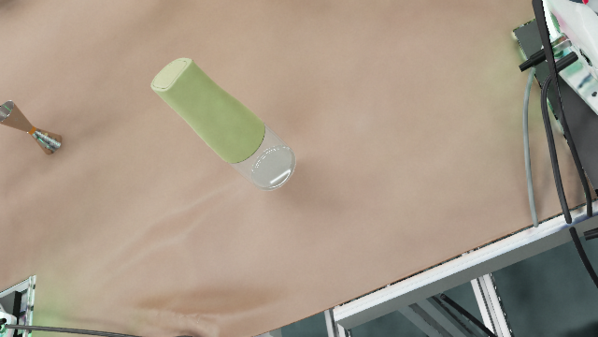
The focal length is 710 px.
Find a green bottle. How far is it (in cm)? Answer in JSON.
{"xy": [265, 173], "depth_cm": 93.4}
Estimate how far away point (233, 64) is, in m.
1.161
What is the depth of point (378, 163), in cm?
89.7
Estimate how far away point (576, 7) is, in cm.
71.8
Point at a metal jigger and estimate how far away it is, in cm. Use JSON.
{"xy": [10, 110], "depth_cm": 127.0}
